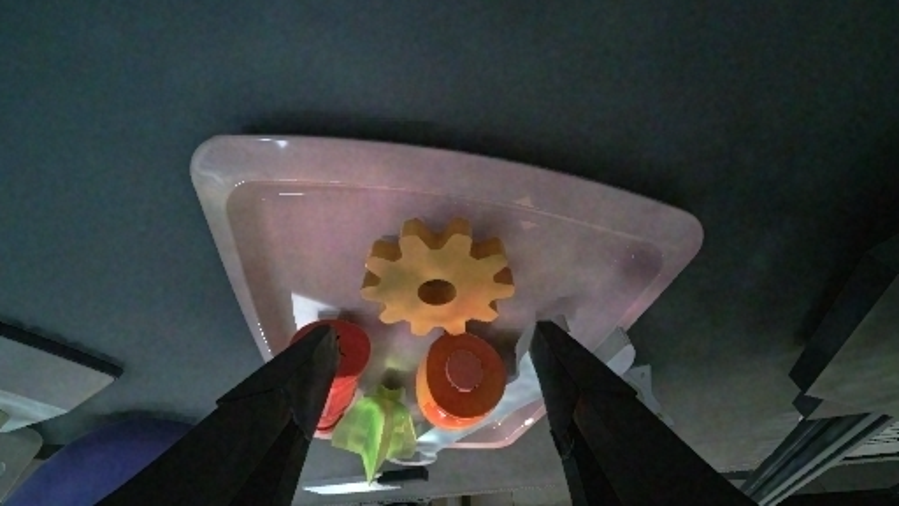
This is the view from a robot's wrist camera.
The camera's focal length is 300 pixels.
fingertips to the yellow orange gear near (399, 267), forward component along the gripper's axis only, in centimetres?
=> 1.6 centimetres
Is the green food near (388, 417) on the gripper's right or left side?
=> left
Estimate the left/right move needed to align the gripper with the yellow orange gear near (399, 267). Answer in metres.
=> left: 0.012 metres
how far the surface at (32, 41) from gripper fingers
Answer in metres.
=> 0.121 metres
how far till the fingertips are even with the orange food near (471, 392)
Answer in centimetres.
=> 0.5 centimetres
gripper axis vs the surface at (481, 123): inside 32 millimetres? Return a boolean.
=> false
